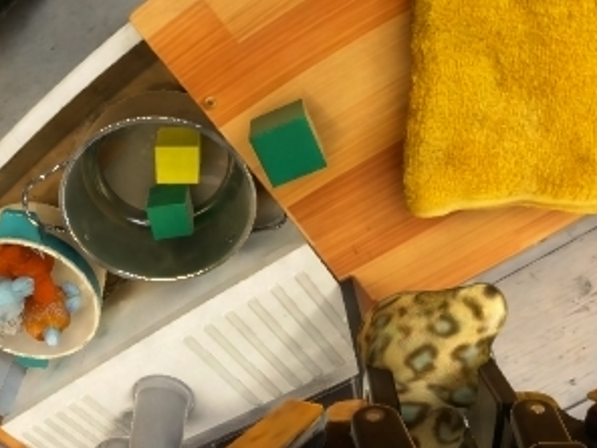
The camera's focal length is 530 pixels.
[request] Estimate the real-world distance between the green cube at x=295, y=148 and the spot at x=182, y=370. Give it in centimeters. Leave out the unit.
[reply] 19.6
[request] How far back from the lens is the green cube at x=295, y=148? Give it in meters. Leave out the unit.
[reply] 0.253
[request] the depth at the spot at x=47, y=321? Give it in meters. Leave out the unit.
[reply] 0.404
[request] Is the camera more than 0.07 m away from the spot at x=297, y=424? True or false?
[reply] True
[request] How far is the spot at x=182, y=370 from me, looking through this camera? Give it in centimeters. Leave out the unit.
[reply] 36.4
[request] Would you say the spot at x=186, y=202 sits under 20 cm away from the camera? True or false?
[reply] False
